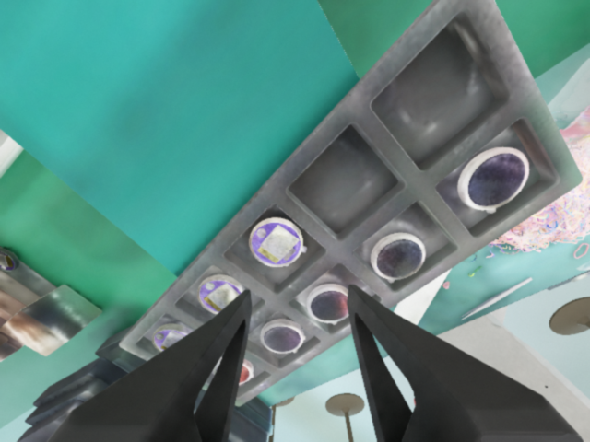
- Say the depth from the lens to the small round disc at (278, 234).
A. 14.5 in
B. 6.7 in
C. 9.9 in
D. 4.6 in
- B
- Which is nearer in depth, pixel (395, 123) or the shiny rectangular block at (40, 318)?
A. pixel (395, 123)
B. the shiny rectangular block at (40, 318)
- A
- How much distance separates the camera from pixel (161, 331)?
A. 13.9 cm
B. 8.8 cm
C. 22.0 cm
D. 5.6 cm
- C
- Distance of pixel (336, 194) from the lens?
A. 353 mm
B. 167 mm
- B
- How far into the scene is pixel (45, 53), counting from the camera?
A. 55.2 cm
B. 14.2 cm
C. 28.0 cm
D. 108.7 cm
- B
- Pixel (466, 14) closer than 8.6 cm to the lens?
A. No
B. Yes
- A
